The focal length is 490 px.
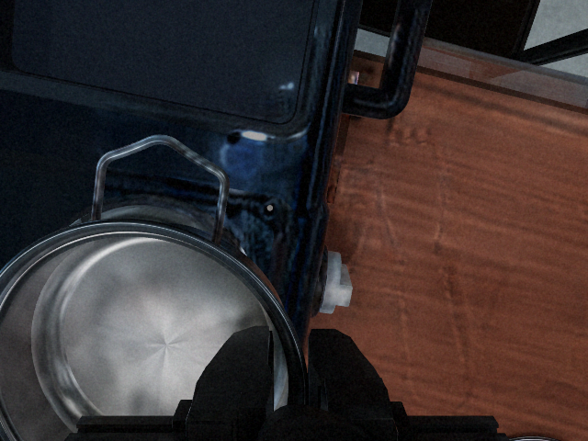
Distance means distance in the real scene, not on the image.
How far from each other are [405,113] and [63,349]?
174mm

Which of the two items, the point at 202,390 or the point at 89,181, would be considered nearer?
the point at 202,390

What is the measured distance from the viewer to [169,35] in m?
0.214

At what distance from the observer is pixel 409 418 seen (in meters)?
0.120

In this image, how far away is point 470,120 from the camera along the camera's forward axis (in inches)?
9.17

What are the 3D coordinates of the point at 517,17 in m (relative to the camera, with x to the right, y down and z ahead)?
(0.325, -0.294, 0.719)

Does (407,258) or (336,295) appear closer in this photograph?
(336,295)

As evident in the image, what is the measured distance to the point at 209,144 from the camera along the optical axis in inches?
7.50

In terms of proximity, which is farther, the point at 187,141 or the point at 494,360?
the point at 494,360

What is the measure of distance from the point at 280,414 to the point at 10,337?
0.327ft

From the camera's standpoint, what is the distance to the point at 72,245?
0.140 metres

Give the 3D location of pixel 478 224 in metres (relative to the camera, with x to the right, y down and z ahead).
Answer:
(0.090, 0.002, 0.242)

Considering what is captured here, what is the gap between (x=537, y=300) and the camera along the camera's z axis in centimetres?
24.9

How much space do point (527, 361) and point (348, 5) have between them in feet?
0.643

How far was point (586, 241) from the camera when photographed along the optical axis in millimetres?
244

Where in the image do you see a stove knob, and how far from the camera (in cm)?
(334, 293), 21.4 cm

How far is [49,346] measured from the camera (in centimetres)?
17.3

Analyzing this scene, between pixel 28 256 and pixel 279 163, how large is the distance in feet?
0.305
